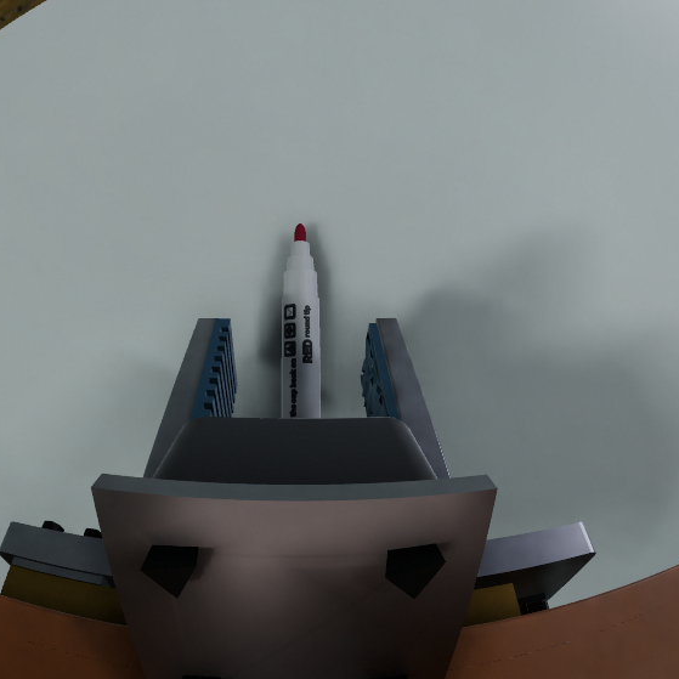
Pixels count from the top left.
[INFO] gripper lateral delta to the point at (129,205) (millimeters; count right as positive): -65
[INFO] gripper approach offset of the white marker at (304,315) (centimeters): 1.9
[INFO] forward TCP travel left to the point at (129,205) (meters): 0.059
